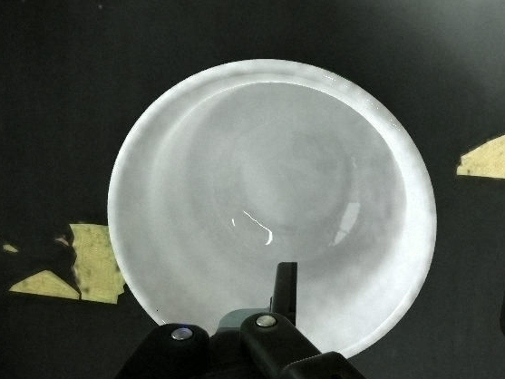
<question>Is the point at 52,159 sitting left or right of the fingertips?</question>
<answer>Left.</answer>
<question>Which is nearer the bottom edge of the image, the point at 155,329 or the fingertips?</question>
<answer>The point at 155,329.</answer>
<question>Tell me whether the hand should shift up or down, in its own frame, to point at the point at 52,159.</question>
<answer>Up.</answer>
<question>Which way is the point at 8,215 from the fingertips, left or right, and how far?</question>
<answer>7.9 inches to the left.</answer>
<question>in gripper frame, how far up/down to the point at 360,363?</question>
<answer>4.0 inches down.</answer>
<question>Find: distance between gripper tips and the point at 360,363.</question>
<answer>5.7 inches.</answer>
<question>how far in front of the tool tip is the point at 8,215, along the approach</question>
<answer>4.6 inches.</answer>
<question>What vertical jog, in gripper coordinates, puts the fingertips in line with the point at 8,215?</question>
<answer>0.4 inches down.</answer>
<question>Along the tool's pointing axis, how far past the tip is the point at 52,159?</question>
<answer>4.5 inches.</answer>
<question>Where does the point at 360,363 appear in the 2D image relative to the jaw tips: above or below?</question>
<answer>Below.</answer>
